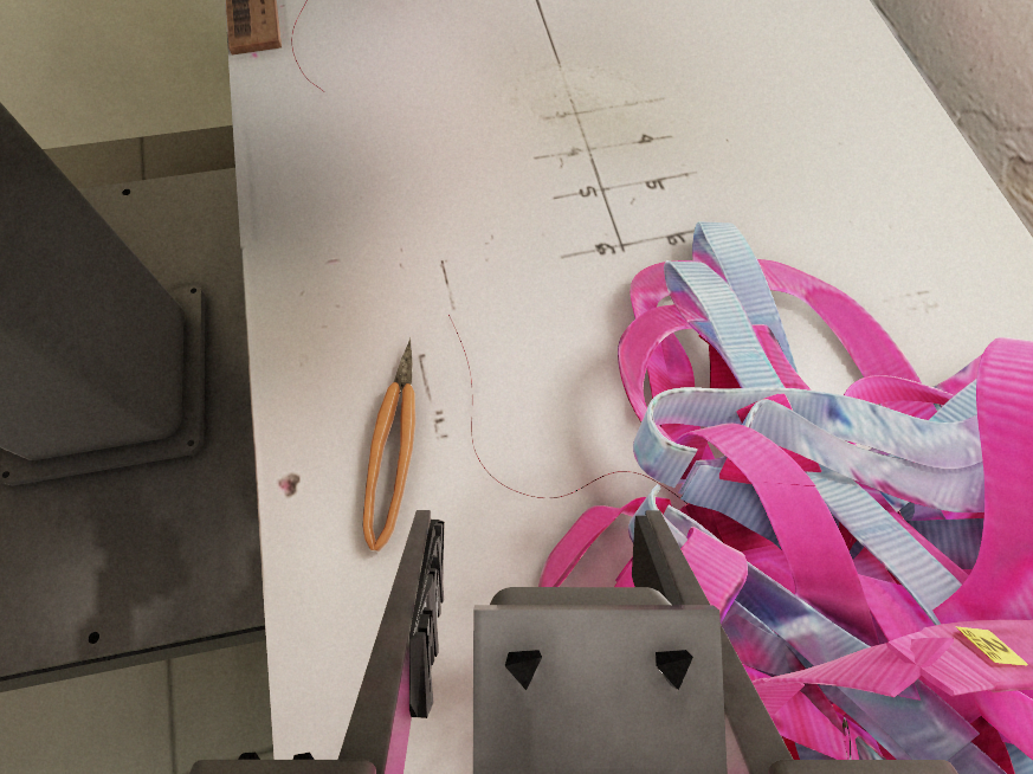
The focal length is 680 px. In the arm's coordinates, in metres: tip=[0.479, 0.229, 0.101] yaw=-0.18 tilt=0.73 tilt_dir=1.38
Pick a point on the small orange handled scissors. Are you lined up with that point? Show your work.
Small orange handled scissors: at (408, 407)
Spot straight below the gripper: (518, 589)
Error right in the picture ≈ -0.053 m
Error up in the picture ≈ 0.082 m
Picture right, in the arm's axes = (cos(yaw), sin(yaw)) = (cos(-0.18), sin(-0.18)) = (0.984, -0.179)
Picture up, in the arm's axes = (-sin(yaw), cos(yaw)) = (0.179, 0.984)
Move = error right * picture right + error up * picture up = -0.053 * (0.984, -0.179) + 0.082 * (0.179, 0.984) = (-0.037, 0.090) m
Target = tip + move = (0.479, 0.229) + (-0.037, 0.090) = (0.442, 0.319) m
Length of the move = sqrt((-0.037)^2 + 0.090^2) = 0.097 m
Lined up (within 0.02 m)? 0.097 >= 0.02, so no
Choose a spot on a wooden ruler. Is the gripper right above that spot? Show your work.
Wooden ruler: at (262, 34)
Spot straight below the gripper: (518, 589)
Error right in the picture ≈ -0.167 m
Error up in the picture ≈ 0.342 m
Picture right, in the arm's axes = (cos(yaw), sin(yaw)) = (cos(-0.18), sin(-0.18)) = (0.984, -0.179)
Picture up, in the arm's axes = (-sin(yaw), cos(yaw)) = (0.179, 0.984)
Move = error right * picture right + error up * picture up = -0.167 * (0.984, -0.179) + 0.342 * (0.179, 0.984) = (-0.103, 0.366) m
Target = tip + move = (0.479, 0.229) + (-0.103, 0.366) = (0.376, 0.595) m
Length of the move = sqrt((-0.103)^2 + 0.366^2) = 0.380 m
Lined up (within 0.02 m)? 0.380 >= 0.02, so no
